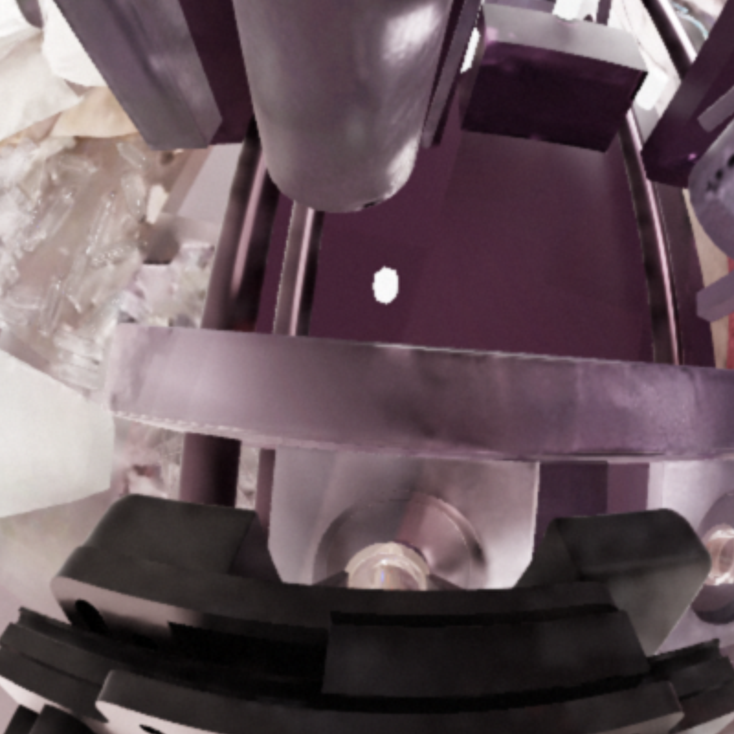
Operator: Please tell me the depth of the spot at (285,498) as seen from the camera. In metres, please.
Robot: 0.170 metres, roughly.
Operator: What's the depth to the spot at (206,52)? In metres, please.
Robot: The spot at (206,52) sits about 0.225 metres away.
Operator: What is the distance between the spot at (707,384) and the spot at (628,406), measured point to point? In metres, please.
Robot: Estimated: 0.048 metres.
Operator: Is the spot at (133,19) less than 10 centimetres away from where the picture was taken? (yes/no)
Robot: No.
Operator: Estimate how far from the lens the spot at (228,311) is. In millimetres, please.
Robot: 250 millimetres from the camera.
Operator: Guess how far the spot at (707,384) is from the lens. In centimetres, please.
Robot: Close to 17.2 centimetres.
